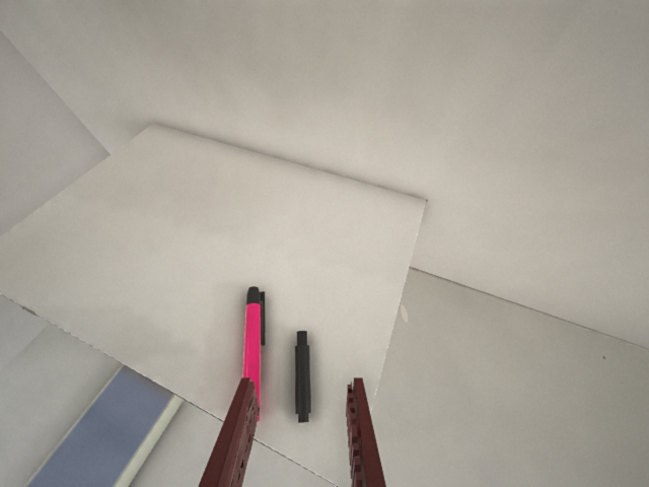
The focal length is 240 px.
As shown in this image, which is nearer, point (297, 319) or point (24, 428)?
point (297, 319)

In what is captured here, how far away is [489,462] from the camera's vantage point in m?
0.22

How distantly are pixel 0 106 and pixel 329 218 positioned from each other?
16.53 inches

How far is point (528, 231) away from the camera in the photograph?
21.2 centimetres

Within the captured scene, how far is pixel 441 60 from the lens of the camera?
5.65 inches

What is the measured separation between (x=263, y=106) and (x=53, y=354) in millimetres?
355

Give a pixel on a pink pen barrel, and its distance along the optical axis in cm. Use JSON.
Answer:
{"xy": [254, 353], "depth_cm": 14.9}

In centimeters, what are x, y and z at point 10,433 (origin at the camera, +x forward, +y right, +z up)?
(23.6, -30.3, -18.3)

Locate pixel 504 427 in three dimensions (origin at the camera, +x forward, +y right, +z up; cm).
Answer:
(23.5, 17.3, -17.7)

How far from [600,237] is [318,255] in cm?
22.1

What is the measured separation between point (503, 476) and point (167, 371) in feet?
0.96

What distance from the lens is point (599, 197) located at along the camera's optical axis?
0.17 meters

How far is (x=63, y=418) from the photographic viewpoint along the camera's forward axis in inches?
9.54

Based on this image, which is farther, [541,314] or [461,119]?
[541,314]

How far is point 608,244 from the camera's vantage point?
193mm

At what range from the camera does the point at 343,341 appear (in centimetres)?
16.1

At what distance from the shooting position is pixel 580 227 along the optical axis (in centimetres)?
19.1

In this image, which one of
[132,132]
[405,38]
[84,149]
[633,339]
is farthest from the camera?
[84,149]
